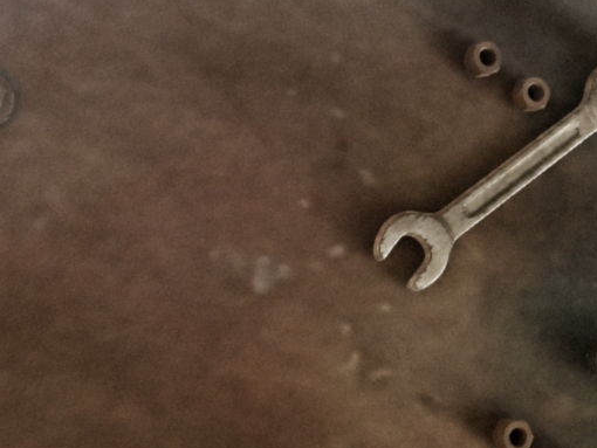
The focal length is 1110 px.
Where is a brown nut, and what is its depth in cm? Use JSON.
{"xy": [527, 435], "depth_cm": 48.0}
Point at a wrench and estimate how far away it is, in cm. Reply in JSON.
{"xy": [596, 109], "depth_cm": 51.7}
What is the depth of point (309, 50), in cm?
47.2
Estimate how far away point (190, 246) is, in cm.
44.2
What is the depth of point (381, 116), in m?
0.481
